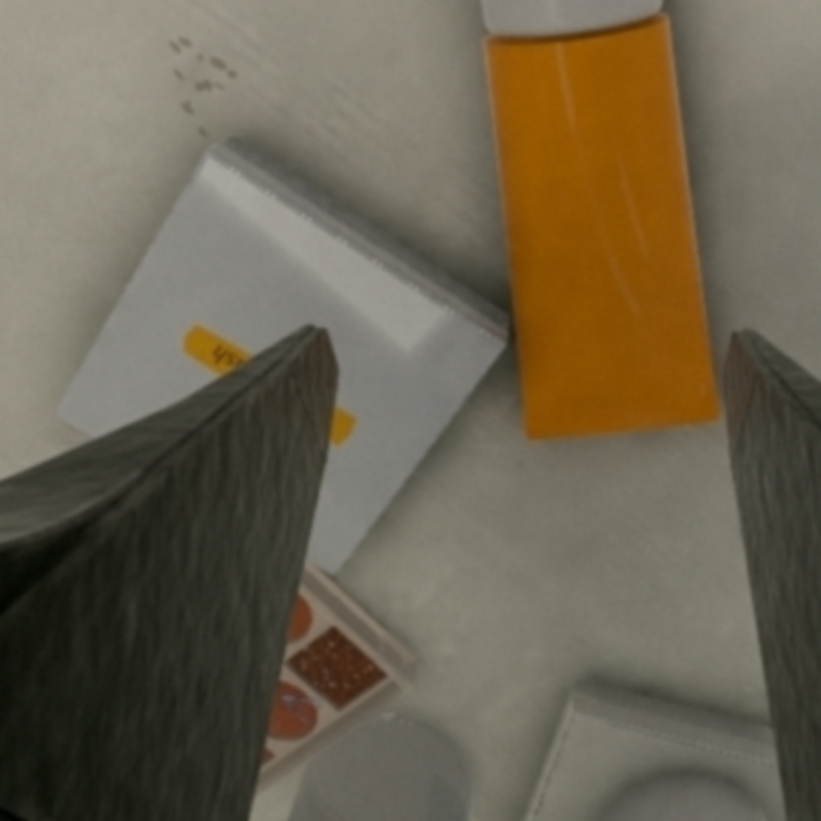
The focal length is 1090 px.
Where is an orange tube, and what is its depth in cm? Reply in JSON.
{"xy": [601, 145], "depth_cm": 20.3}
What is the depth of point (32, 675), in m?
0.072
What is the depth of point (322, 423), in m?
0.145
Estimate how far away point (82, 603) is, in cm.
7.9
